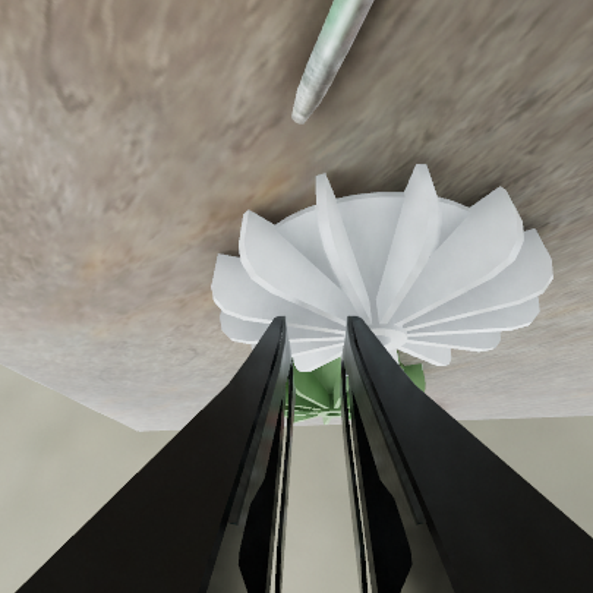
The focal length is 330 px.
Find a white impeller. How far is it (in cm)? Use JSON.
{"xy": [382, 274], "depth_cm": 9.8}
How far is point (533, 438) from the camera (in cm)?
97.3
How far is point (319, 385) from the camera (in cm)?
18.7
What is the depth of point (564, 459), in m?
0.932
